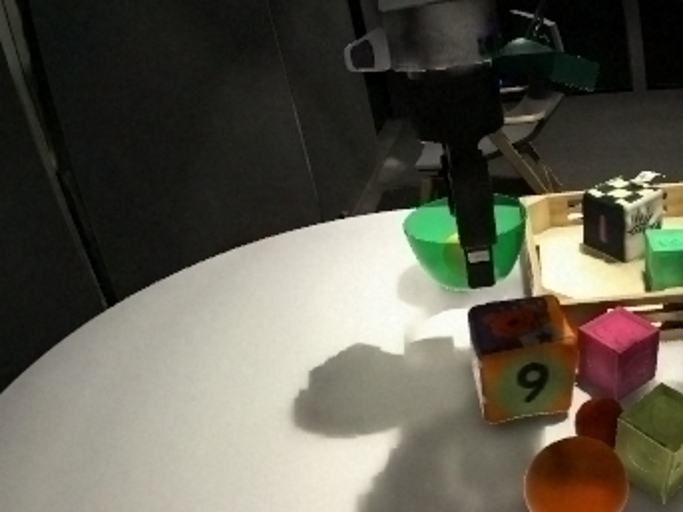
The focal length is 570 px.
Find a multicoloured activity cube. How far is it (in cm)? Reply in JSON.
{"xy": [506, 341], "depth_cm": 44.0}
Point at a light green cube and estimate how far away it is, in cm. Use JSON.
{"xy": [650, 439], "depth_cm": 34.7}
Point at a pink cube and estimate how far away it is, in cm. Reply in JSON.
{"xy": [608, 363], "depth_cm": 45.4}
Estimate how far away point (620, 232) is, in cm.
62.4
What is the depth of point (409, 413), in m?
0.515
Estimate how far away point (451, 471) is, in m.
0.440
